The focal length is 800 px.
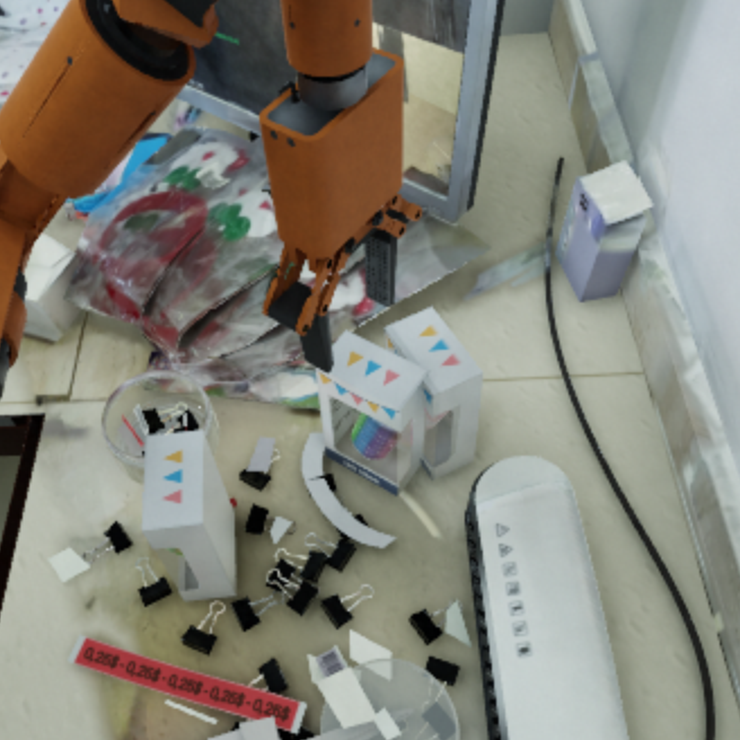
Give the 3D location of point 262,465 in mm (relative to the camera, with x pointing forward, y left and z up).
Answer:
(729, 100, -89)

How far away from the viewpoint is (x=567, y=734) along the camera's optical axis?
1.741 ft

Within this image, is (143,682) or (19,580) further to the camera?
(19,580)

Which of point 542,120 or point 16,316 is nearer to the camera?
point 16,316

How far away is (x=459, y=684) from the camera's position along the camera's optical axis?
0.613 m

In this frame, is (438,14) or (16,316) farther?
(438,14)

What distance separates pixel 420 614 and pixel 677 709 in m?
0.203

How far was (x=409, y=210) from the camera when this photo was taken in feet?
1.759

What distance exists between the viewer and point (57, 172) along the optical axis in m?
0.395

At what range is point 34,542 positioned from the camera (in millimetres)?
694

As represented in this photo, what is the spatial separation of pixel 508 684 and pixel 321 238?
13.41 inches

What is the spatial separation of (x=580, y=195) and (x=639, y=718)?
482mm

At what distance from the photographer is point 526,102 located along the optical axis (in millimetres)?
1052

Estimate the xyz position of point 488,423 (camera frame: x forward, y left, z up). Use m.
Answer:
(0.760, -0.111, -0.051)

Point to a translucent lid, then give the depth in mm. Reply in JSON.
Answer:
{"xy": [427, 738], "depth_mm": 577}

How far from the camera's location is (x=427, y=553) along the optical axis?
0.680 metres

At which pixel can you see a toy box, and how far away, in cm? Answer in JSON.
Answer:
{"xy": [362, 375], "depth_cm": 62.4}

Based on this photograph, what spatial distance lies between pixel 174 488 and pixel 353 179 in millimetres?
260

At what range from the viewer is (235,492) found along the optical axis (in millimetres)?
720
